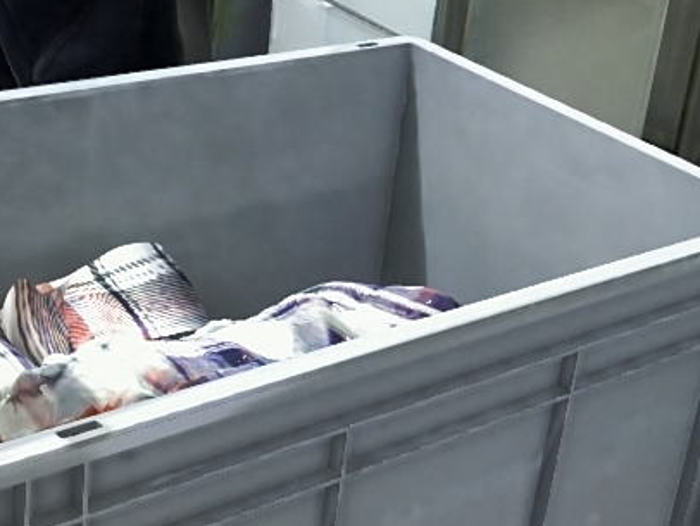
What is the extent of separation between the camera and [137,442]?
726 millimetres

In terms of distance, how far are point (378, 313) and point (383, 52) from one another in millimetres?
238

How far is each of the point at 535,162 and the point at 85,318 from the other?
363mm

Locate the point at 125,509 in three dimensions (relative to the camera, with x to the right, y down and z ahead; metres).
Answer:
(-0.106, 0.116, 0.757)

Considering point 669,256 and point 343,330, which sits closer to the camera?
point 669,256

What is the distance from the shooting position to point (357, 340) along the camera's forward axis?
815 mm

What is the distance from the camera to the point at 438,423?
0.89m

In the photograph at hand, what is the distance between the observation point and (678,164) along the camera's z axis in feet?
3.61

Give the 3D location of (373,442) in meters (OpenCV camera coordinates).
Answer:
(0.012, 0.096, 0.857)

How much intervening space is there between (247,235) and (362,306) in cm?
14.8

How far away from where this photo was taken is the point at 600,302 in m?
0.94

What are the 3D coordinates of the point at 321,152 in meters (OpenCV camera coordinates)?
(-0.022, -0.087, 1.266)

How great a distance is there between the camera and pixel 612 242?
1155mm

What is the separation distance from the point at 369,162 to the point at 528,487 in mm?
409

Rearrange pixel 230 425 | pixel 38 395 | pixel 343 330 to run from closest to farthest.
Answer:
1. pixel 230 425
2. pixel 38 395
3. pixel 343 330

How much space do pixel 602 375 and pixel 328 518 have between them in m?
0.21

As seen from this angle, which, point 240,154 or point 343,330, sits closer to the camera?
point 343,330

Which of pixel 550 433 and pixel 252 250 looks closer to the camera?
pixel 550 433

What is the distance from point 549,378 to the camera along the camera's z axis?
940 mm

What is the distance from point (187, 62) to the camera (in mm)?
1400

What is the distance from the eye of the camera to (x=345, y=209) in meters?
1.31

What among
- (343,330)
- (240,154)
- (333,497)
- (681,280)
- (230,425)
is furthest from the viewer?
(240,154)

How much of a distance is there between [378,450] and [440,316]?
80mm
